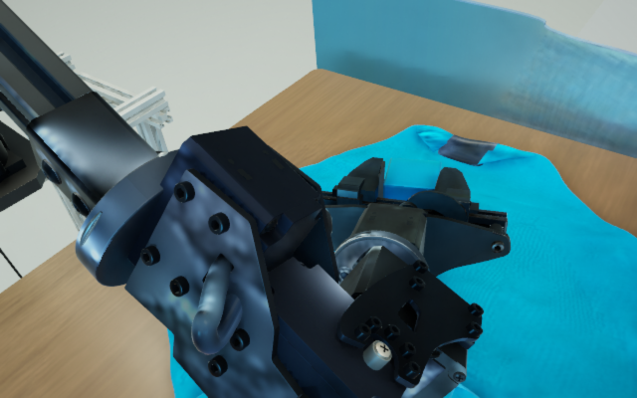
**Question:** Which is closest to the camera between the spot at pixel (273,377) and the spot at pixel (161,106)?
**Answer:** the spot at pixel (273,377)

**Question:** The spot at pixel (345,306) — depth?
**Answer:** 0.145m

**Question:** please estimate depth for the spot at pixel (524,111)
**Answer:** 0.517m

